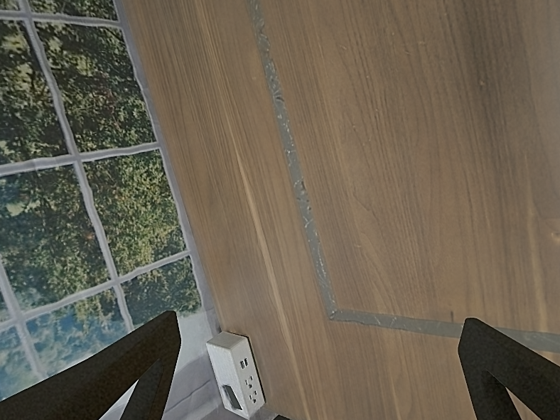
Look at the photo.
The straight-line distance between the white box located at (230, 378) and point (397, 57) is 55.8 centimetres.
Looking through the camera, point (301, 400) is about 58.9 centimetres away.
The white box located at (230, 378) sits 62.3 centimetres from the camera.
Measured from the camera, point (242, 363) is 61.8 centimetres away.
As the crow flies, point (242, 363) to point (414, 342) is 31.8 centimetres.
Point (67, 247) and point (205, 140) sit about 26.0 centimetres from each other.
